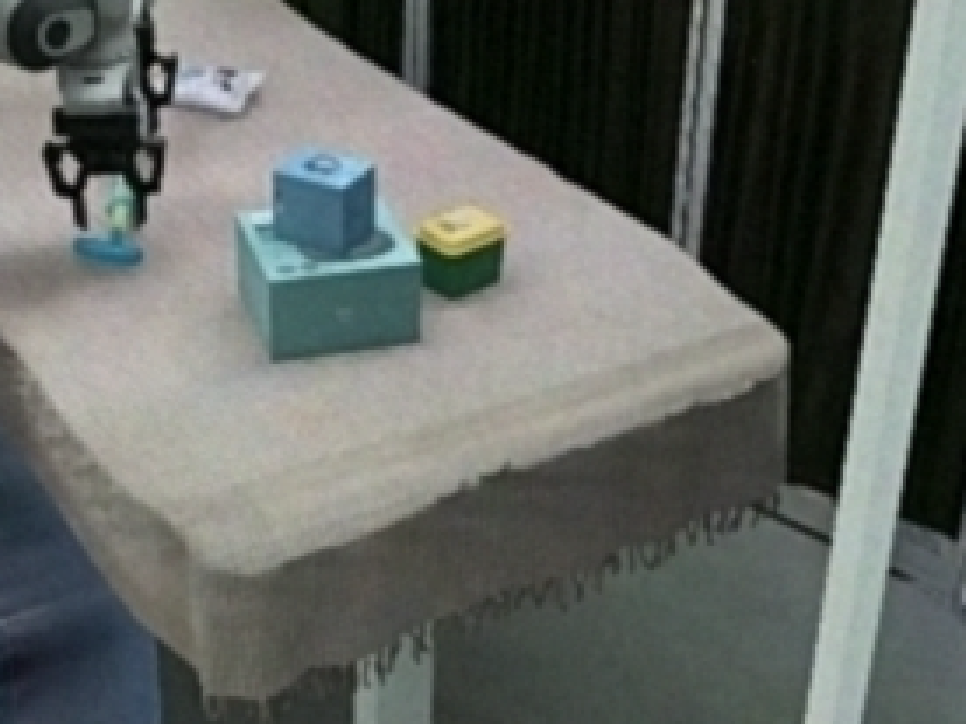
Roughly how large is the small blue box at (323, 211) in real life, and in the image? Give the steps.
Physical size ≈ 10.8 cm
Opposite edges: (323, 150), (323, 251)
Apparent size = 251 − 150 = 101 px
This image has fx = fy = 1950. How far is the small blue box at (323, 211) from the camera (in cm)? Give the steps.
Distance = focal length × physical size / apparent size = 1950 × 10.8 / 101 = 208.5 cm
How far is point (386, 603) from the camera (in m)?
1.861
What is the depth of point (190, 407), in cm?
193.5
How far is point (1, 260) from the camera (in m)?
2.203
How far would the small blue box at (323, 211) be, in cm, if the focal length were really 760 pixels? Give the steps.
Distance = focal length × physical size / apparent size = 760 × 10.8 / 101 = 81.3 cm
